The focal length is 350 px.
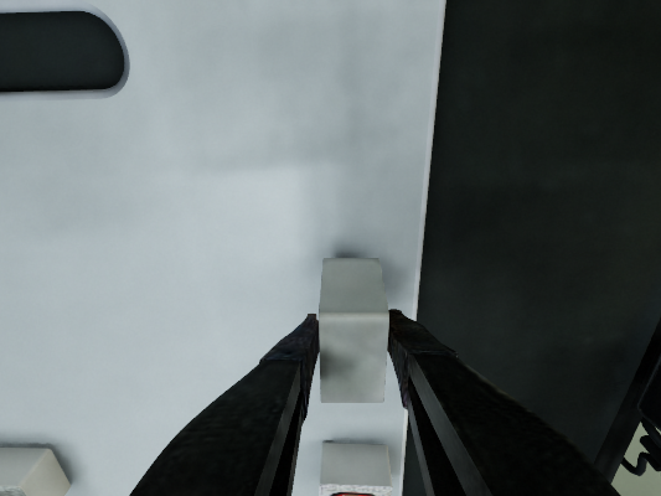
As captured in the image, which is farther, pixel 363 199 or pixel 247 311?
pixel 247 311

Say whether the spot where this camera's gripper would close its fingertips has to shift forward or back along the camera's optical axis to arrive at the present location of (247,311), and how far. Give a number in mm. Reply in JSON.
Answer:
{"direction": "forward", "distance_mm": 32}

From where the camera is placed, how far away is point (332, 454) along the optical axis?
0.623ft

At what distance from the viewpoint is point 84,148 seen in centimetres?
12.7

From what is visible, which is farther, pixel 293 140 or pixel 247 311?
pixel 247 311

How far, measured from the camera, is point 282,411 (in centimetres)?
7.6

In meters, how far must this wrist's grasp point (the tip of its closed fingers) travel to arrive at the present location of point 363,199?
0.045

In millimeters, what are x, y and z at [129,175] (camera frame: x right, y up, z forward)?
(-72, 26, 131)

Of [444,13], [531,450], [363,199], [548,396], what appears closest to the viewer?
[531,450]

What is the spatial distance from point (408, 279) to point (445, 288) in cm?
2.1

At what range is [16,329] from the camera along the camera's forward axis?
16.6 cm

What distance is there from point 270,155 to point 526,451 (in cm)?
10.9

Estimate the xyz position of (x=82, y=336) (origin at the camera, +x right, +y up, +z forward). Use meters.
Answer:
(-0.114, -0.041, 0.167)

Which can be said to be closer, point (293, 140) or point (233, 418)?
point (233, 418)

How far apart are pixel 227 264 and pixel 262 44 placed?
0.268ft

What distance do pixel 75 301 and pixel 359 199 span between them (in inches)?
5.15

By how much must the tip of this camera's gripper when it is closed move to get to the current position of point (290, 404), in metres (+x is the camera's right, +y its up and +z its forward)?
(-0.017, -0.011, -0.042)

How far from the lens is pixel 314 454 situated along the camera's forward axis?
0.669 feet

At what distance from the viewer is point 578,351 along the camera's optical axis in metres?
0.171

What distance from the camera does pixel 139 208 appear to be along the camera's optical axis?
137mm

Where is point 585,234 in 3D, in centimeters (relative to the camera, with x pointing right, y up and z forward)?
(10.6, 0.5, 14.2)

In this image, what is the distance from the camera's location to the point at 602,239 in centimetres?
14.3

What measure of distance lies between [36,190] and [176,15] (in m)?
0.083

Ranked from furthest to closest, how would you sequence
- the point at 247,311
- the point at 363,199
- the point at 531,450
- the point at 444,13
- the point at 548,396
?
1. the point at 548,396
2. the point at 247,311
3. the point at 363,199
4. the point at 444,13
5. the point at 531,450

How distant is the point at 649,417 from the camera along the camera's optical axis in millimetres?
167

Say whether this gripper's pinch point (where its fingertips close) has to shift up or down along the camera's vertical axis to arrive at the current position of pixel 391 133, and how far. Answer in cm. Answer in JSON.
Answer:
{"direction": "up", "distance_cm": 6.5}

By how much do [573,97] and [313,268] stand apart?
113 millimetres
